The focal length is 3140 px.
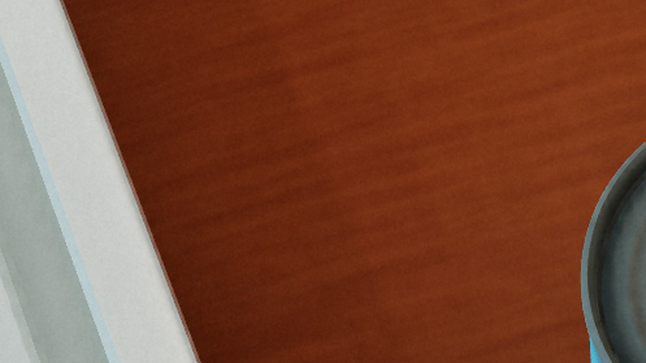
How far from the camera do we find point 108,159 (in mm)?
529

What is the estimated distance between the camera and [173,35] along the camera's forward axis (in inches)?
23.20

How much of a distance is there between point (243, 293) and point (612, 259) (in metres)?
0.11

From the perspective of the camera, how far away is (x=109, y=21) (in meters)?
0.59

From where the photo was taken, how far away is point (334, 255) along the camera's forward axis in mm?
560

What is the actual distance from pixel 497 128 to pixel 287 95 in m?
0.04

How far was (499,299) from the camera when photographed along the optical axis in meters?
0.55

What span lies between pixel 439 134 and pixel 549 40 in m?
0.03

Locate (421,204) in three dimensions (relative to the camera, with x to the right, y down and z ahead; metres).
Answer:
(0.018, 0.004, 0.564)

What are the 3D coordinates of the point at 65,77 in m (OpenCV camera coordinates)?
(-0.044, -0.018, 0.539)

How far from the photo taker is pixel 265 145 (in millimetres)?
574

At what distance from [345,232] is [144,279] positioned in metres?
0.06

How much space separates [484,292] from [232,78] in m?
0.07

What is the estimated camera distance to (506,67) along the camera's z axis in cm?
57.8

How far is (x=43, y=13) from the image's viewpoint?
0.55 m

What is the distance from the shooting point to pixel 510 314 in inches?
21.64

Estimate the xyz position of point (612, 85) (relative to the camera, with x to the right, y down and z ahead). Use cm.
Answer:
(5.3, -1.8, 57.4)

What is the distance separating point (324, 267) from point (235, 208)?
0.02 meters
